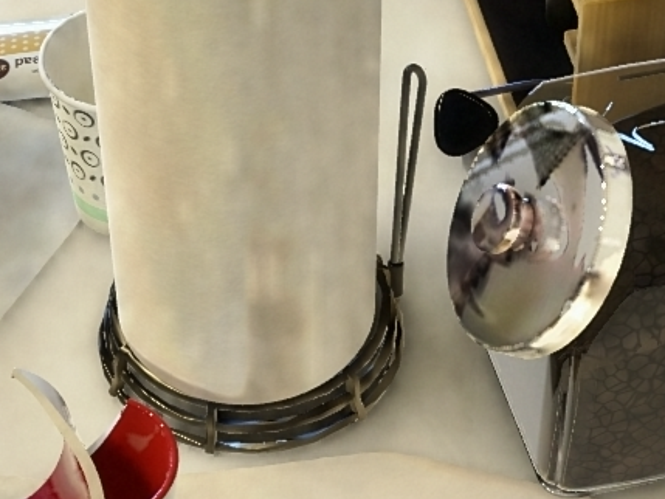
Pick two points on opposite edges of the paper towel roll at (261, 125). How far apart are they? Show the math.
Real span ≈ 13.9 cm
Endpoints: (97, 125), (379, 125)
Apparent span = 379 − 97 = 282 px
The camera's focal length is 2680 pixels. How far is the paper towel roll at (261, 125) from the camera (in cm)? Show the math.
Depth = focal length × real span / apparent span = 2680 × 13.9 / 282 = 132.1 cm
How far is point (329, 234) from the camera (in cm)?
134.1
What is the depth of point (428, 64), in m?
1.64
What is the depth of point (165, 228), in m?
1.33
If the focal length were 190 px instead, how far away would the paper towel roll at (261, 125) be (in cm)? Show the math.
Depth = focal length × real span / apparent span = 190 × 13.9 / 282 = 9.4 cm
